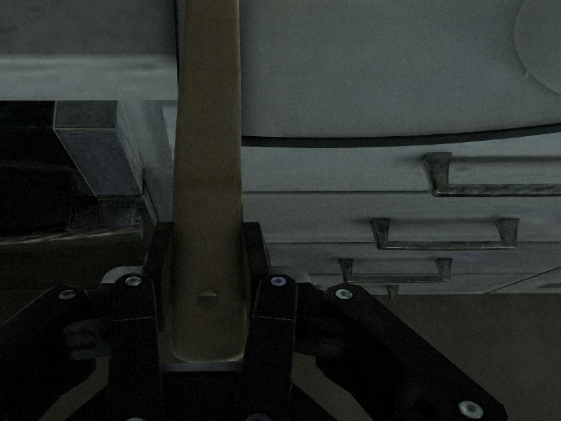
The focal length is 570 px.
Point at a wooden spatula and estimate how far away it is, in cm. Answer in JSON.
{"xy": [206, 42], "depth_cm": 23.6}
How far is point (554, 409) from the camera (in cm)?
111.5
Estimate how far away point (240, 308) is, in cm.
19.9
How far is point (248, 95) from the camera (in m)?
0.250
